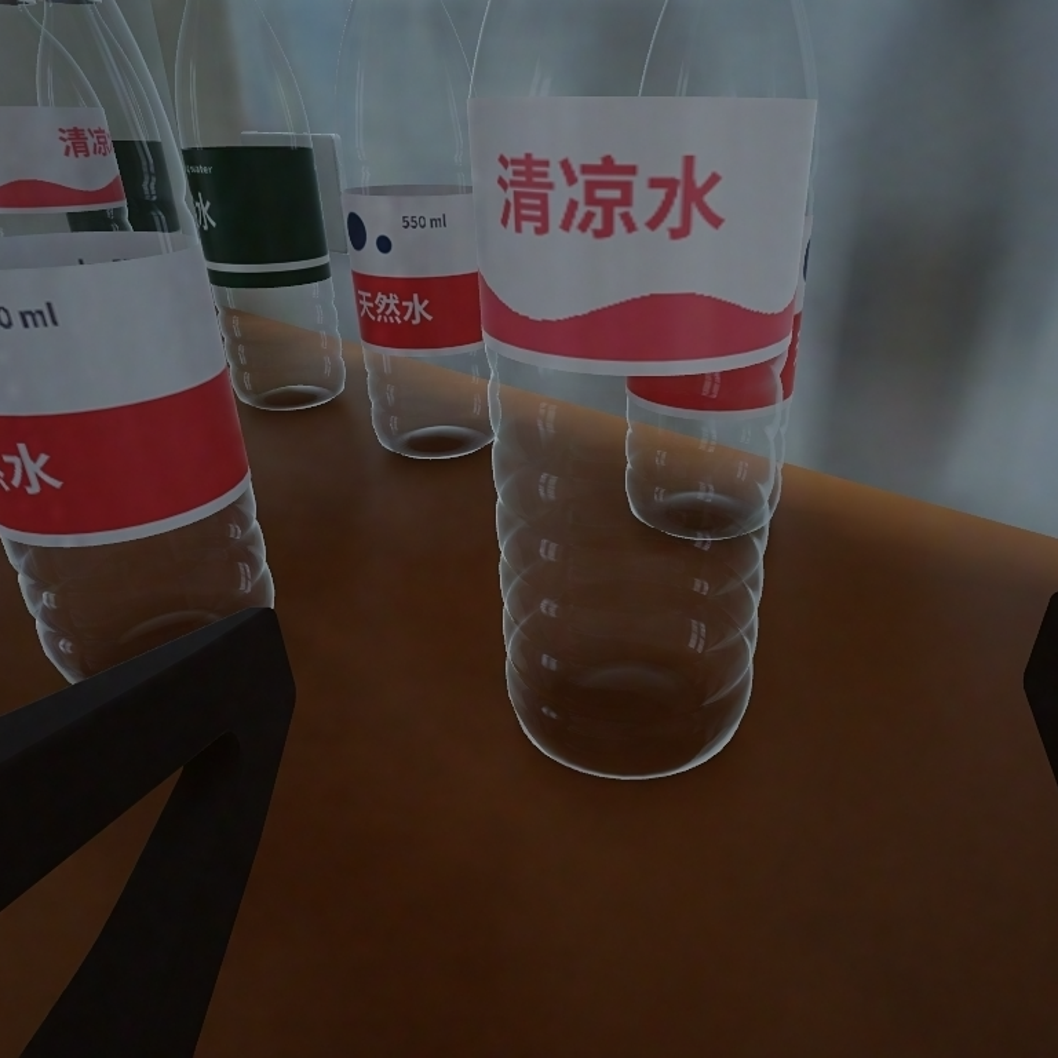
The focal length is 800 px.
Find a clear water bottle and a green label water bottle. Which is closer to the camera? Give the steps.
Clear water bottle: pixel (615, 362), depth ≈ 14.6 cm
Green label water bottle: pixel (221, 138), depth ≈ 38.0 cm
Depths: 14.6 < 38.0
Answer: clear water bottle
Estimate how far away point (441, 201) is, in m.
0.33
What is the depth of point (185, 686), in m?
0.07
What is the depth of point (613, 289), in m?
0.14
